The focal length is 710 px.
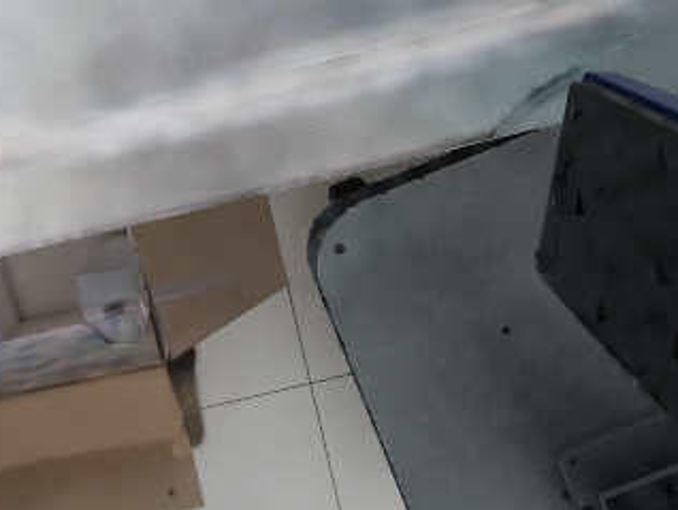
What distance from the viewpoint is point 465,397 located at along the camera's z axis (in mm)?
844

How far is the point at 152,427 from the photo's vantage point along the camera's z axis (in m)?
0.822

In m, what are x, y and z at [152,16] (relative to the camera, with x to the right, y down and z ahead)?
(-0.057, -0.073, 0.207)

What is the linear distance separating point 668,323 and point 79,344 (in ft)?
3.045

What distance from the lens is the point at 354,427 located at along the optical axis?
121.9cm

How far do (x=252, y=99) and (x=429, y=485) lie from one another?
72.1cm

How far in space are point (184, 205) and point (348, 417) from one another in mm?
1036

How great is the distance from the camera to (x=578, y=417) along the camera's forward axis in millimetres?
873

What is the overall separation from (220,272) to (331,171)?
57.5 cm

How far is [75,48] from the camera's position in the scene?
0.204m

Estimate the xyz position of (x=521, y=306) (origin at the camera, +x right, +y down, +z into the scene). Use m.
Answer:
(0.191, 0.053, 0.835)

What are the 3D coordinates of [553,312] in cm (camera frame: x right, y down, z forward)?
(22.6, 6.0, 84.3)

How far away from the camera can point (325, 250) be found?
30.77 inches

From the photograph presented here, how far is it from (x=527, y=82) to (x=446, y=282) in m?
0.592

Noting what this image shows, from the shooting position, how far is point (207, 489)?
3.920 ft

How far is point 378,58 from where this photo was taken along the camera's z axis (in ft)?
0.727

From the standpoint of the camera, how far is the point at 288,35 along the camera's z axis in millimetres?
216
